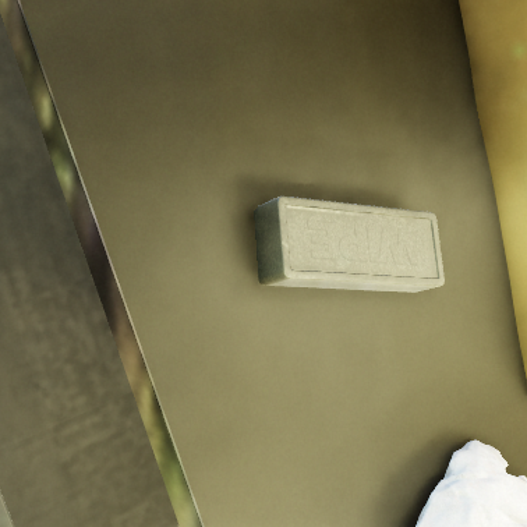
how wide would u say the grey long block is
A rough figure will do. Don't use digits.
five centimetres
distance from camera to the grey long block? A rough figure will do. Don't use digits.
fifty-five centimetres
